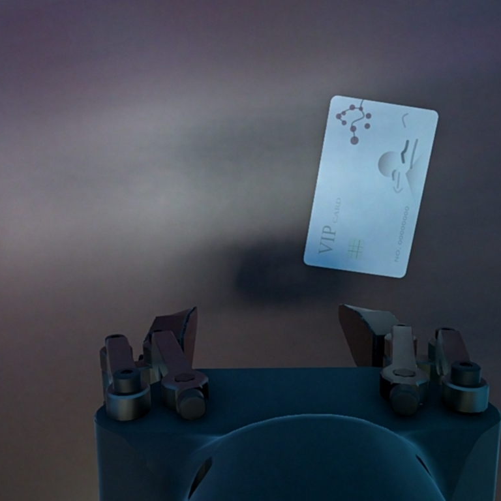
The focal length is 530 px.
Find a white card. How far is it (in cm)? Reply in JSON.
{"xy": [363, 191], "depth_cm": 26.9}
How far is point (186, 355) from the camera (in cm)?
18.3
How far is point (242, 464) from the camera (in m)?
0.086
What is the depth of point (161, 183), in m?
0.269
